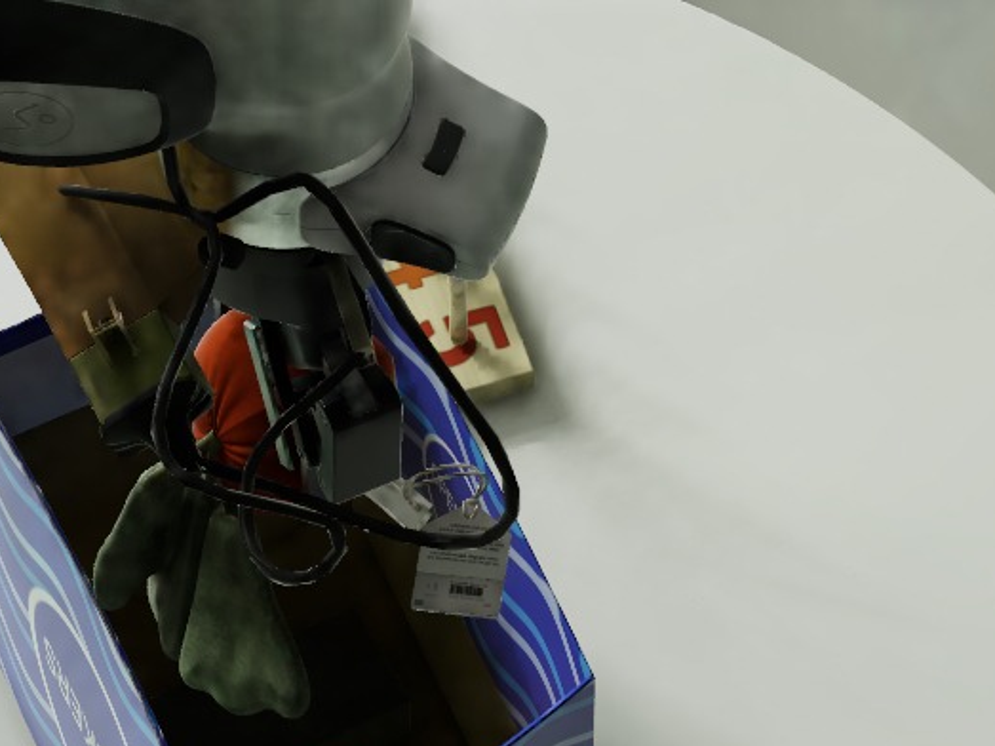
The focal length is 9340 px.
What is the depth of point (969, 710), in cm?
372.8
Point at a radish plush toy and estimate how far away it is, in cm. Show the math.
Location: (172, 530)
Opposite edges: (122, 512), (309, 683)
Apparent size = √((309 - 122)² + (683 - 512)²) = 253 px
Physical size ≈ 9.2 cm
Distance from the camera = focal length × physical size / apparent size = 9340 × 9.2 / 253 = 339.6 cm
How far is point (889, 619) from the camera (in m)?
3.747
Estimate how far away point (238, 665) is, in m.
3.399
